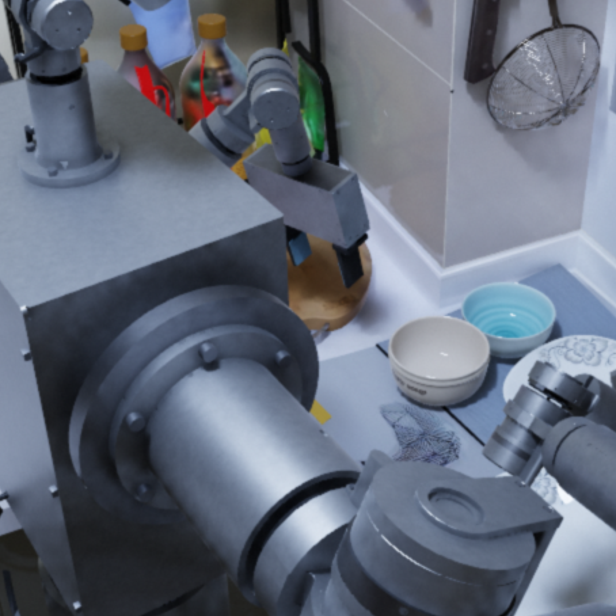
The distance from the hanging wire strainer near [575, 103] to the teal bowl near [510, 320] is 0.30 m.
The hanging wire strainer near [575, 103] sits 1.45 m from the camera.
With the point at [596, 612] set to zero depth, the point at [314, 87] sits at 0.97 m.
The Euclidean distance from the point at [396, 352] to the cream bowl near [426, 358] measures 0.05 m.
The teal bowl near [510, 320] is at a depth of 1.58 m.
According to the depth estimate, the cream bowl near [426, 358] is 1.53 m from the camera.
